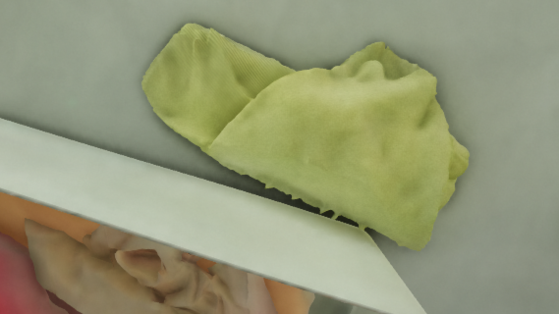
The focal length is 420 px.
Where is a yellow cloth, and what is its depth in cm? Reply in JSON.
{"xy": [322, 148], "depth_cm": 29.0}
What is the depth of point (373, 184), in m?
0.292
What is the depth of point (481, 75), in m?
0.326
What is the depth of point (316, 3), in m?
0.318
